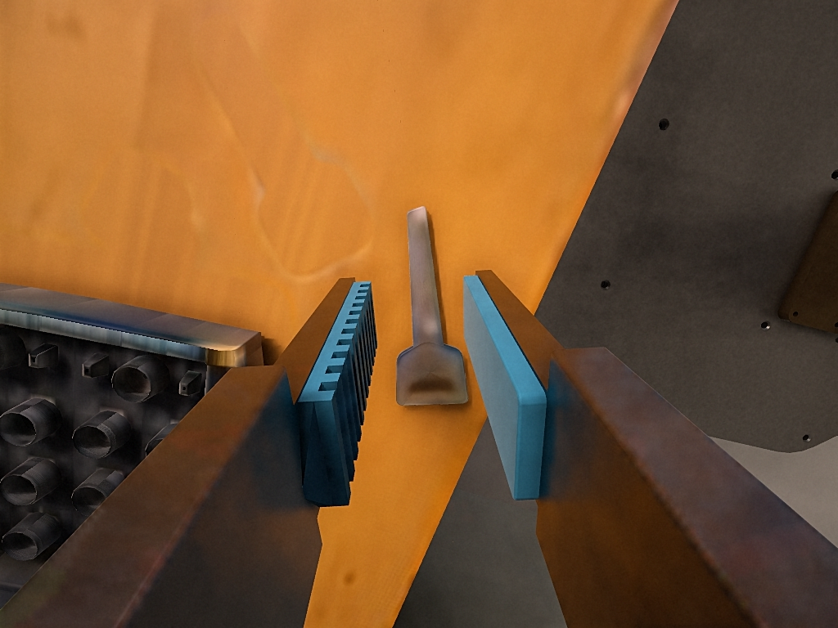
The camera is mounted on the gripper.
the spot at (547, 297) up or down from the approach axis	Down.
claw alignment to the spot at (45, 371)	Left 10cm, down 2cm.
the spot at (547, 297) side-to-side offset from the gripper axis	Right 17cm.
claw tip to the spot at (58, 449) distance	11cm.
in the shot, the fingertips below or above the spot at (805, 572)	Above.
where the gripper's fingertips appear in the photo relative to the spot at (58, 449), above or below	Above.
